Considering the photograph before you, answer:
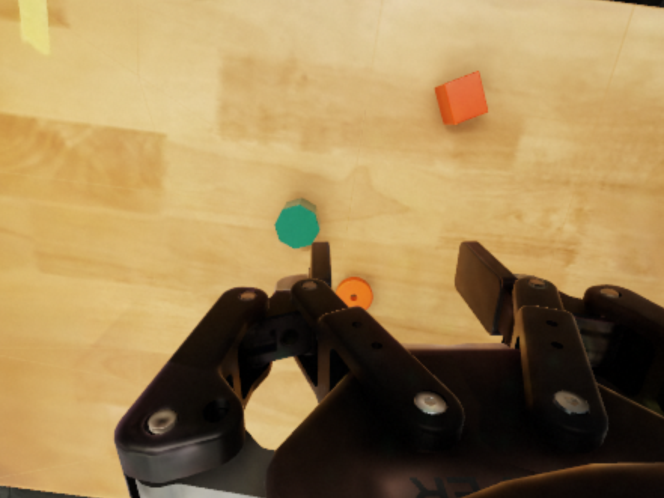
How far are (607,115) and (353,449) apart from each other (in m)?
0.401

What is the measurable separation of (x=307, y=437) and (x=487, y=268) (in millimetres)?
95

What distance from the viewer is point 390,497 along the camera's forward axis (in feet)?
0.202

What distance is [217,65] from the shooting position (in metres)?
0.341

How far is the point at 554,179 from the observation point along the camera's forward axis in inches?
14.67

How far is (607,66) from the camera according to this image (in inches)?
13.63

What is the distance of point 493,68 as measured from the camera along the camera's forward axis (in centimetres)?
34.5

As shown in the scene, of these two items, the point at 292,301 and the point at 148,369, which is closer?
the point at 292,301

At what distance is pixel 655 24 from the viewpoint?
338 mm

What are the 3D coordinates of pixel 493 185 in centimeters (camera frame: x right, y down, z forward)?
(14.7, -5.7, 37.3)

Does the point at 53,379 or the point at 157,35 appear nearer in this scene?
the point at 157,35

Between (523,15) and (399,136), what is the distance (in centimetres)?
13.4

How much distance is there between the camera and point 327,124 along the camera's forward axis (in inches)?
14.01

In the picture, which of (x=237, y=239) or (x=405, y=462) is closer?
(x=405, y=462)

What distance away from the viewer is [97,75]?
0.341 m

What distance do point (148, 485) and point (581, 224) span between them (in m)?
0.419

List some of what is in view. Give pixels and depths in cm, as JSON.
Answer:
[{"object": "green block", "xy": [303, 227], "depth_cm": 34.3}, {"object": "red-orange cube block", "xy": [467, 103], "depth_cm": 32.1}]

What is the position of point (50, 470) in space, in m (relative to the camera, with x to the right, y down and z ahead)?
(-0.345, 0.272, 0.466)
